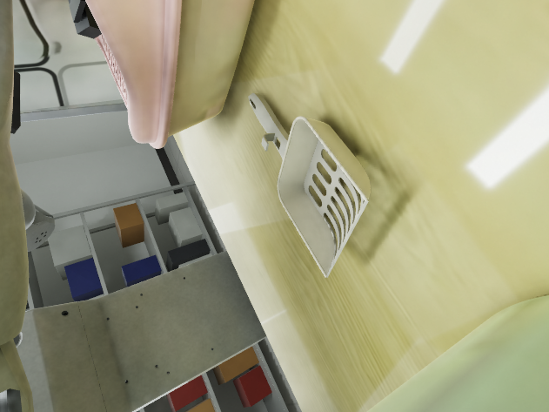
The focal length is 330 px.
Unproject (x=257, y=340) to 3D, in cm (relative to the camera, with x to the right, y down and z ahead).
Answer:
(-2.9, 24.6, 62.8)

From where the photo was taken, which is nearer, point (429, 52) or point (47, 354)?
point (429, 52)

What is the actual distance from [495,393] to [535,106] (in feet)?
0.448

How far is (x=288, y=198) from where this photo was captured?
0.344 metres

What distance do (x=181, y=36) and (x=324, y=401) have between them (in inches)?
18.19

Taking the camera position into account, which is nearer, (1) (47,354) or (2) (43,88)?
(1) (47,354)

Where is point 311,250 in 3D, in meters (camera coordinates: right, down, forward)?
(0.034, 0.039, 0.302)

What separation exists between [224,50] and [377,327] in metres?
0.322

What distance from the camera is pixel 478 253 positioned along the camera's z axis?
209 mm

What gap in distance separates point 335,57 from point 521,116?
0.146m

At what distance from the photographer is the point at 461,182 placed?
0.205m

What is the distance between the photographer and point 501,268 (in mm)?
200

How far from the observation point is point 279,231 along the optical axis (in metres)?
0.423

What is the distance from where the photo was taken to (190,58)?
33.5cm

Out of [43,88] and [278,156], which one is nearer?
[278,156]

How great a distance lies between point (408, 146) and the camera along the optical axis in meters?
0.230

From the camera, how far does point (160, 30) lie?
0.949 ft
